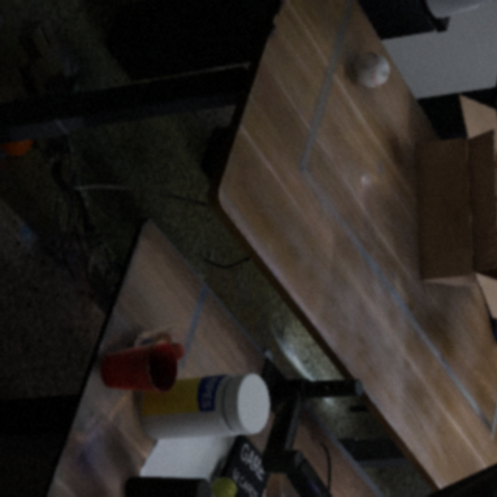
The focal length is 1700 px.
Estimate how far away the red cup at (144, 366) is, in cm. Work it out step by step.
Physical size ≈ 12.9 cm
Opposite edges: (101, 366), (176, 366)
Size in pixels = 176 − 101 = 75 px
Depth = focal length × physical size / size in pixels = 1700 × 12.9 / 75 = 292.4 cm
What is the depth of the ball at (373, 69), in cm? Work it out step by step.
Physical size ≈ 7.6 cm
Opposite edges: (354, 69), (389, 69)
Size in pixels = 389 − 354 = 35 px
Depth = focal length × physical size / size in pixels = 1700 × 7.6 / 35 = 369.1 cm
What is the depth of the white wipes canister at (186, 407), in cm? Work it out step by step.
Physical size ≈ 23.4 cm
Opposite edges: (138, 410), (269, 402)
Size in pixels = √((269 − 138)² + (410 − 402)²) = 131 px
Depth = focal length × physical size / size in pixels = 1700 × 23.4 / 131 = 303.7 cm
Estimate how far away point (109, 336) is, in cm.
297.3
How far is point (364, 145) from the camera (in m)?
3.63
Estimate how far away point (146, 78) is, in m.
4.38
